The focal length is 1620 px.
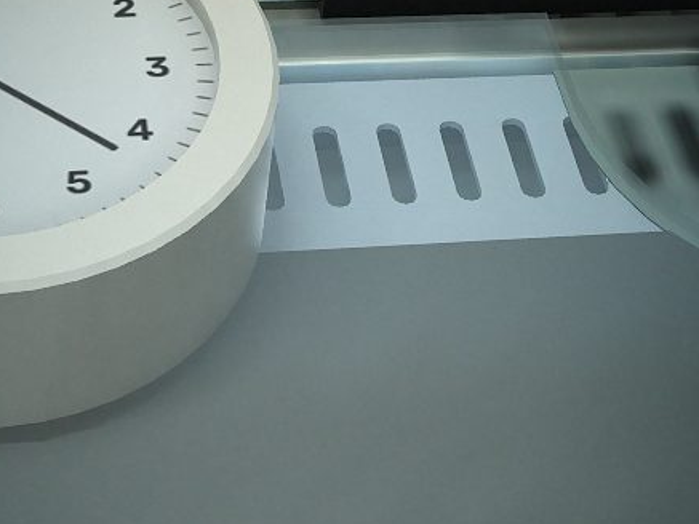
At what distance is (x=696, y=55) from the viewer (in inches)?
11.64

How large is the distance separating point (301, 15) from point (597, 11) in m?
0.055

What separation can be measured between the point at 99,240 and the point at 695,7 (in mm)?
147

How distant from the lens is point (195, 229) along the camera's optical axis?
21.1cm

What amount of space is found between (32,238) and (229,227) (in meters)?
0.029

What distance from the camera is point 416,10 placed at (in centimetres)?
29.5

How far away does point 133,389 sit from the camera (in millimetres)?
227

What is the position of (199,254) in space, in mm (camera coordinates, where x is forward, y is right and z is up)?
(216, -20, 1)

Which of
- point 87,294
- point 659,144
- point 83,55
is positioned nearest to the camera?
point 87,294

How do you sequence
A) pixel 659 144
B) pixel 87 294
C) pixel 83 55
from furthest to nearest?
1. pixel 659 144
2. pixel 83 55
3. pixel 87 294

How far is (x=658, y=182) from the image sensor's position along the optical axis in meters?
0.275

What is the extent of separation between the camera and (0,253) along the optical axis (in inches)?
7.94

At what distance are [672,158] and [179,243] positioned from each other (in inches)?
4.14

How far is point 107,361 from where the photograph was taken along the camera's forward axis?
218 mm

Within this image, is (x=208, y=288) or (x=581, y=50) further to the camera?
(x=581, y=50)

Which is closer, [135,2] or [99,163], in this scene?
[99,163]

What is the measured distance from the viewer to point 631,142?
0.921ft

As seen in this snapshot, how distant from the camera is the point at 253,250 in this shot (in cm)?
23.9

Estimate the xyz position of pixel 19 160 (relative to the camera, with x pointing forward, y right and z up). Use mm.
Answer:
(217, -44, 14)

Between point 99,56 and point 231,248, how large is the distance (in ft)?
0.112

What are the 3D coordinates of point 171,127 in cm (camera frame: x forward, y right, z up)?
(22.4, -2.5, 1.9)

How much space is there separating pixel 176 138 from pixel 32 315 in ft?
0.114
